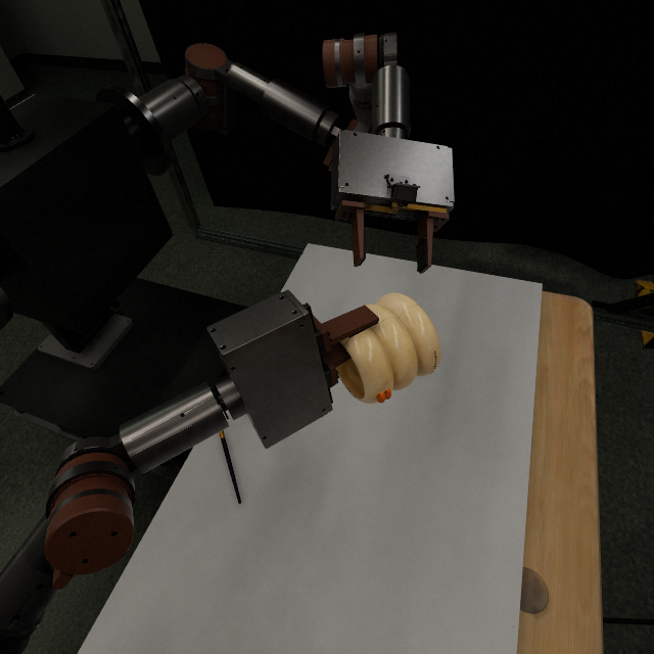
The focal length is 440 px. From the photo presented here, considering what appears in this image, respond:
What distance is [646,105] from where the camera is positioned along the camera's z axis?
1.263 m

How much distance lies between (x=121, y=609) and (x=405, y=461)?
42.7 cm

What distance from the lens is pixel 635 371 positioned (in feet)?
4.740

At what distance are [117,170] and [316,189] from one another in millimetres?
1265

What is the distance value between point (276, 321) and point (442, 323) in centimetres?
51.2

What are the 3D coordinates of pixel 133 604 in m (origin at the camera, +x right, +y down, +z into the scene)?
(-0.251, 0.359, 0.565)

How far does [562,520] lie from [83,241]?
0.851 metres

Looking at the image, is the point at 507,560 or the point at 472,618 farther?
the point at 507,560

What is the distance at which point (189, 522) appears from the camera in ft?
2.048

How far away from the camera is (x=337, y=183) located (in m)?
0.503

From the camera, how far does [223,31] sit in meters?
1.497

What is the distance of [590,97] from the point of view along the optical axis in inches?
52.29

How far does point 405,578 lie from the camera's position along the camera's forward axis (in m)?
0.563

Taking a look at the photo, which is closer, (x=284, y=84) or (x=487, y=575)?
(x=487, y=575)

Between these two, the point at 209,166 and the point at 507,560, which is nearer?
the point at 507,560

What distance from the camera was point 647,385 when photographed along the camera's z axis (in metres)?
1.409

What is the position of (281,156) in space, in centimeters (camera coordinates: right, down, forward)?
(-19.3, -72.3, 185.3)

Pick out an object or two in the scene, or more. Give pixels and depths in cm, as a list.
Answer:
- cream ring shaped container (389, 355): 44.7 cm
